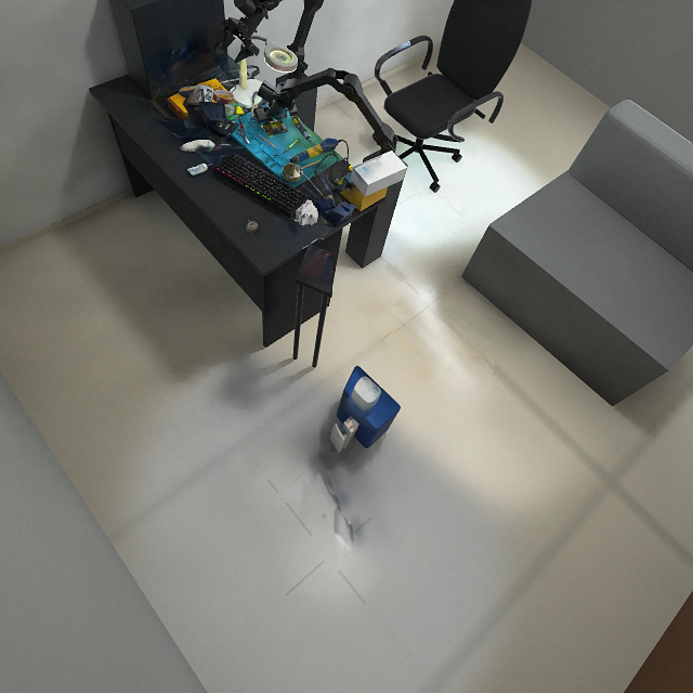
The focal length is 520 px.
[request] Okay, the dark blue soldering iron stand near (334, 210) versus point (633, 161): which one's closer to the camera?
[reply] The dark blue soldering iron stand near (334, 210).
[request] Order the black office chair near (489, 44) and point (276, 91) by distance to the camera: which is closest?
[reply] Point (276, 91).
[request] how far is the black office chair near (489, 44) from the white magnifier lamp near (277, 54) in real life
Report lengths in cm. No need to be exact.
[reply] 126 centimeters.
[request] Which of the two, the white magnifier lamp near (277, 54) or point (448, 38), is further from the camera?
[reply] Point (448, 38).
[request] How far away does point (357, 232) sit from the point where this was shot? Report lengths in cm. No need to be exact.
[reply] 260 centimeters.
